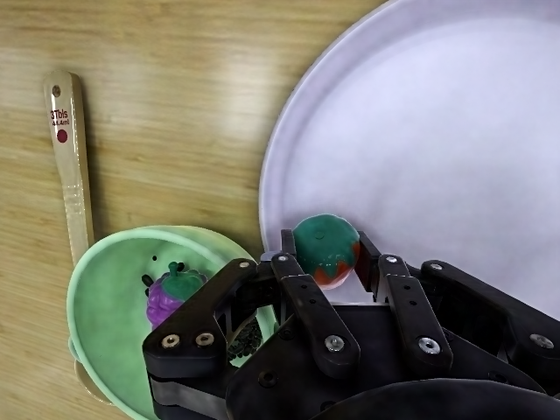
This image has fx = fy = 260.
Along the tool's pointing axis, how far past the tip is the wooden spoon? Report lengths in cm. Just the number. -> 5.3
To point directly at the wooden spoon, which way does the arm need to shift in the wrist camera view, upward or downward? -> up
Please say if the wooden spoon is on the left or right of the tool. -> left
